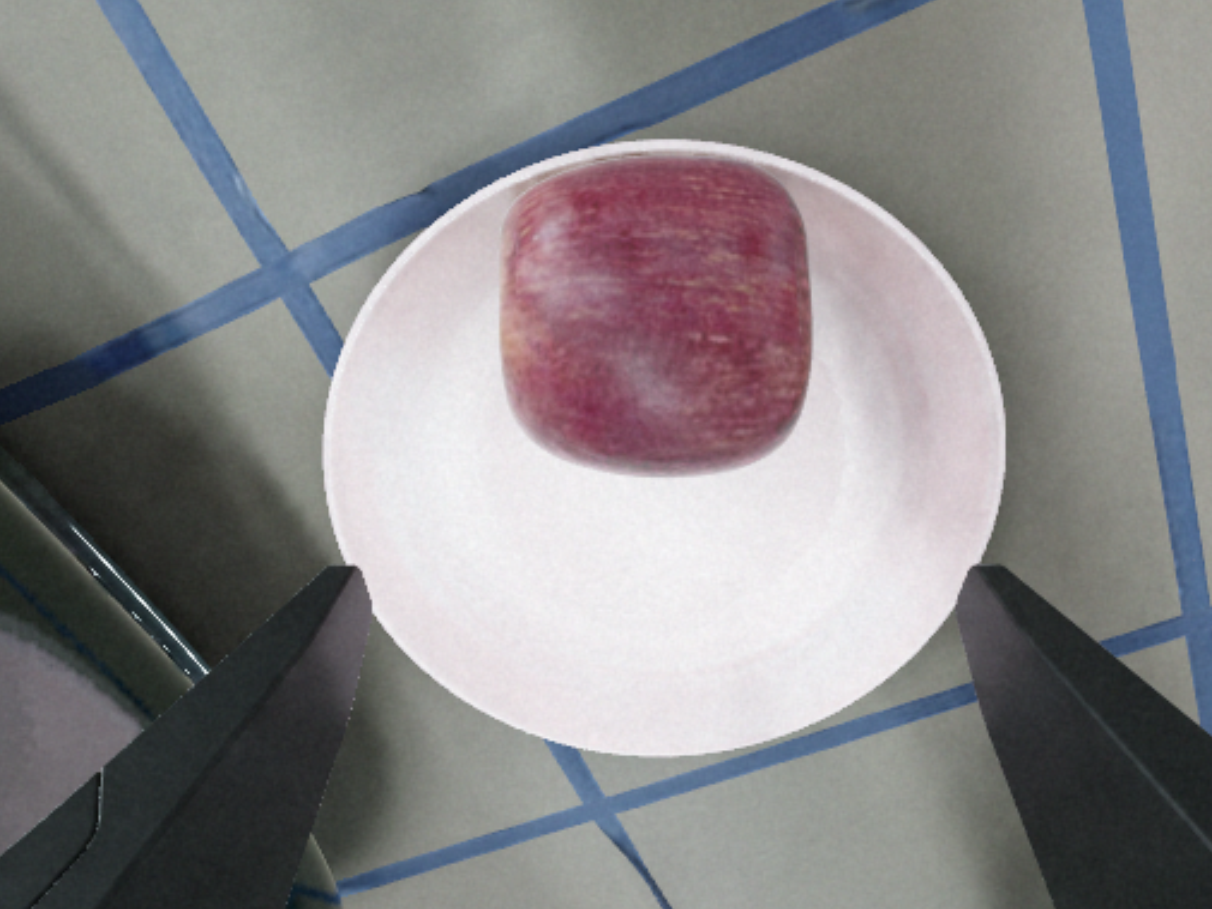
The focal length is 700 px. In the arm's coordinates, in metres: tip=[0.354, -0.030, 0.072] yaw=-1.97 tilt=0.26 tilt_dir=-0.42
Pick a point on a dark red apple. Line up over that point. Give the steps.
Dark red apple: pixel (697, 286)
Going straight down, the gripper lands at: (656, 457)
Gap right in the image ≈ 0.008 m
Gap up in the image ≈ 0.036 m
Image right, in the arm's axes = (cos(yaw), sin(yaw)) = (cos(-1.97), sin(-1.97)) = (-0.389, -0.921)
Image up, in the arm's axes = (-sin(yaw), cos(yaw)) = (0.921, -0.389)
Move = gap right * image right + gap up * image up = 0.008 * (-0.389, -0.921) + 0.036 * (0.921, -0.389) = (0.030, -0.021) m
Target = tip + move = (0.354, -0.030) + (0.030, -0.021) = (0.384, -0.051) m
Length of the move = sqrt(0.030^2 + (-0.021)^2) = 0.037 m
Lined up before the move (within 0.02 m)? 0.037 >= 0.02, so no
